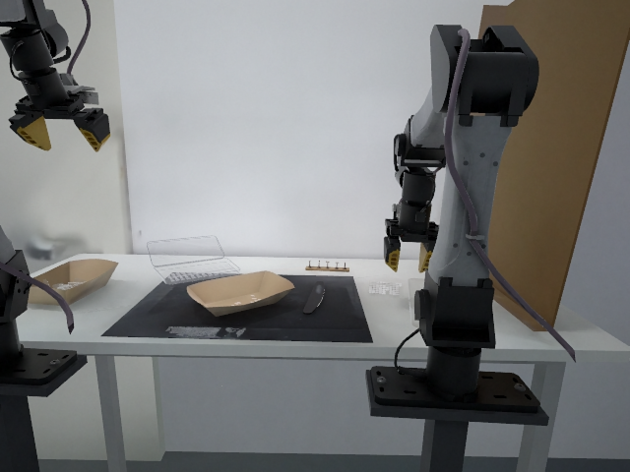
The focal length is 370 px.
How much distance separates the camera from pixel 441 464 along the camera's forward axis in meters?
0.49

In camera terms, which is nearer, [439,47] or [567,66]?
[439,47]

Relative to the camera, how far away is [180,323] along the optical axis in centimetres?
67.5

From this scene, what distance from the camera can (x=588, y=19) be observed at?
0.66 meters

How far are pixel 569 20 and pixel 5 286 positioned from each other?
1026 millimetres

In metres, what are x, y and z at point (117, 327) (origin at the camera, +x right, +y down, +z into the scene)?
(-0.343, 0.160, 0.652)

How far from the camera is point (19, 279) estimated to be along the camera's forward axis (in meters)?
0.51

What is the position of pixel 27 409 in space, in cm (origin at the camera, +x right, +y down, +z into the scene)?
(-42.3, 25.5, 55.1)

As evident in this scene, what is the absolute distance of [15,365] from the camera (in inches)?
19.89

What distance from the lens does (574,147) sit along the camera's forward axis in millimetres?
660

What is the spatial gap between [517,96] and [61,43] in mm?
737

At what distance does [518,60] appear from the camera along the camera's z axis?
1.257 ft

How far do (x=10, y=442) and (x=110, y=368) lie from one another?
0.59 metres

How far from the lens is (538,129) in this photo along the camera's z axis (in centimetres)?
77.0

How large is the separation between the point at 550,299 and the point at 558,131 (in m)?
0.32

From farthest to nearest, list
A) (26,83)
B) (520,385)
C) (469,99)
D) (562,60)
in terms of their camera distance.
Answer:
(562,60) → (26,83) → (520,385) → (469,99)

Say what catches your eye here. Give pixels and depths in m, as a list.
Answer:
- clear plastic case [205,258]: 1.018 m
- black work mat [349,319]: 0.707 m
- tan paper tray [213,291]: 0.768 m

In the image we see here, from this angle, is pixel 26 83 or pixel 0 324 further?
pixel 26 83
